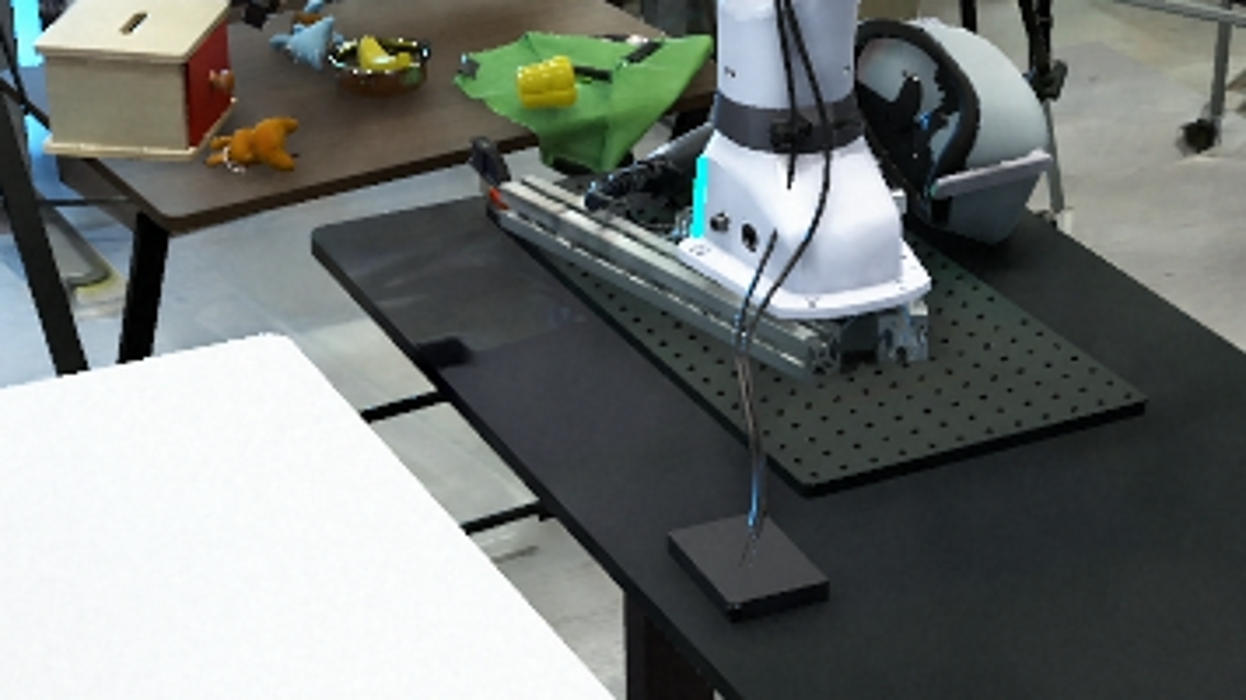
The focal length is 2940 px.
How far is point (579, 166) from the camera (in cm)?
286.6
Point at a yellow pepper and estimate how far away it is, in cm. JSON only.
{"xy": [533, 82], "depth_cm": 285.8}
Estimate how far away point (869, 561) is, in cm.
208.4
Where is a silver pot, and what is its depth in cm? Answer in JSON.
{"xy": [348, 54], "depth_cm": 297.1}
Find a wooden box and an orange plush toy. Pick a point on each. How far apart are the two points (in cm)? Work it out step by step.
Wooden box: pixel (131, 71), depth ~ 274.5 cm
Orange plush toy: pixel (264, 145), depth ~ 273.2 cm
Offset across the image ~ 14.4 cm
Depth offset = 274.5 - 273.2 = 1.3 cm
Total distance = sqrt(offset across the image**2 + depth offset**2) = sqrt(14.4**2 + 1.3**2) = 14.5 cm
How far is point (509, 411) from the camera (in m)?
2.29
